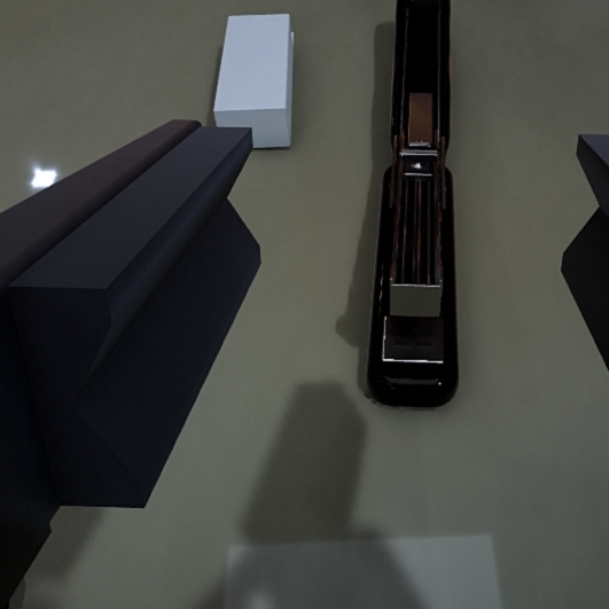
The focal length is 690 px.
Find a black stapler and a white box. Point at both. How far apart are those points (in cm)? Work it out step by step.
Black stapler: at (419, 361), depth ≈ 20.9 cm
White box: at (267, 104), depth ≈ 28.5 cm
Offset across the image ≈ 11.3 cm
Depth offset = 28.5 - 20.9 = 7.6 cm
Distance = sqrt(offset across the image^2 + depth offset^2) = sqrt(11.3^2 + 7.6^2) = 13.6 cm
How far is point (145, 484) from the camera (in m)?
0.061
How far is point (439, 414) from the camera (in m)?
0.210
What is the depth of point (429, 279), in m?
0.205
